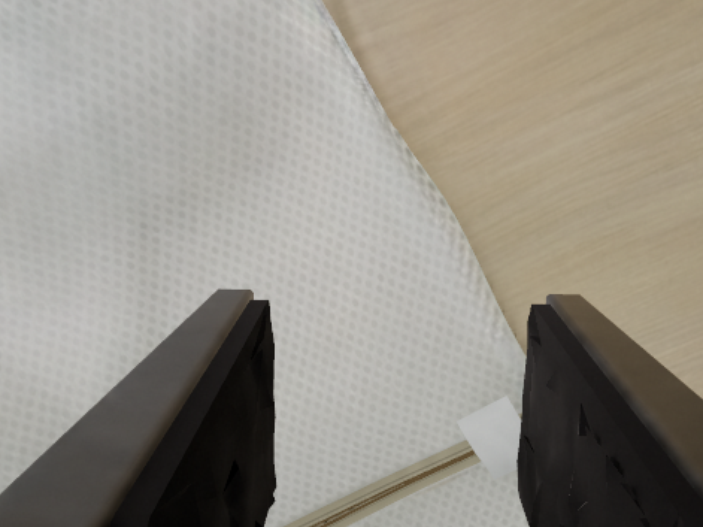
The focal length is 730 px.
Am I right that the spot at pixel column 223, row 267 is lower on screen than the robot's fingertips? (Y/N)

N.

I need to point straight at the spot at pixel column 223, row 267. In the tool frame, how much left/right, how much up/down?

To line the gripper up with the spot at pixel column 223, row 267 in its own frame, it should move 60 millimeters left and 27 millimeters down.

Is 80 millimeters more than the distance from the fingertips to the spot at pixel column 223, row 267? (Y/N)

N.

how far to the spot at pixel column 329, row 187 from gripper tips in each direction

Looks like 21 millimeters left, 2 millimeters up and 176 millimeters forward.

